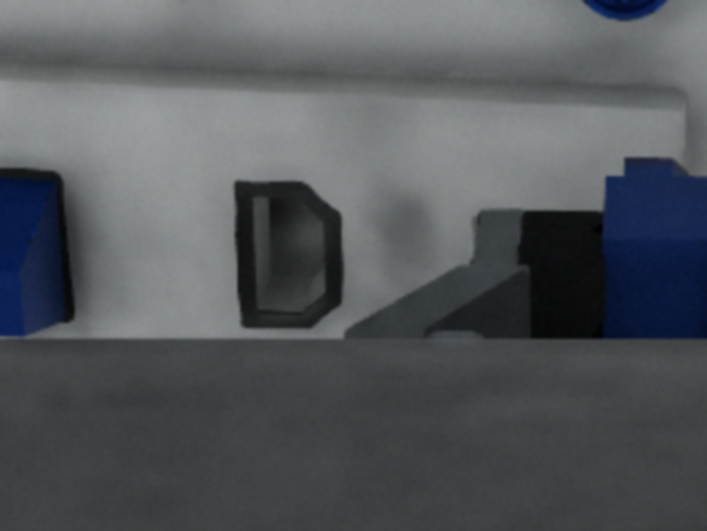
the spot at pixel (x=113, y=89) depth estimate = 26 cm
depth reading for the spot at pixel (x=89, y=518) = 15 cm
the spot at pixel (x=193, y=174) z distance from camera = 26 cm
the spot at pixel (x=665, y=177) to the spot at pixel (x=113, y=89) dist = 8 cm
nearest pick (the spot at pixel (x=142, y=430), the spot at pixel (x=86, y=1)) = the spot at pixel (x=142, y=430)
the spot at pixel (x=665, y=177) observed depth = 21 cm
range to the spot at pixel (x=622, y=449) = 15 cm
